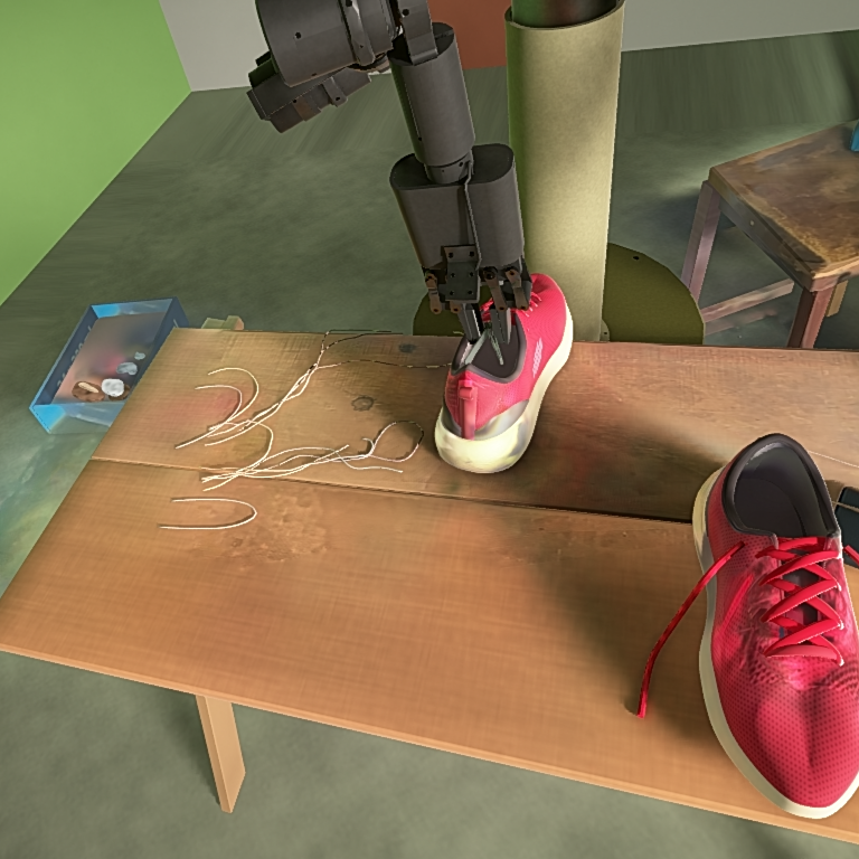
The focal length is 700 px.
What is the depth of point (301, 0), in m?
0.423
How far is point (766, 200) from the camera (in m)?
1.268
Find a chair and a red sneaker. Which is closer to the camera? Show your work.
Chair: pixel (817, 213), depth ~ 121.8 cm
Red sneaker: pixel (815, 745), depth ~ 47.0 cm
Comparison: 47.0 < 121.8
Closer to the camera: red sneaker
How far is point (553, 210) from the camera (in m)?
1.100
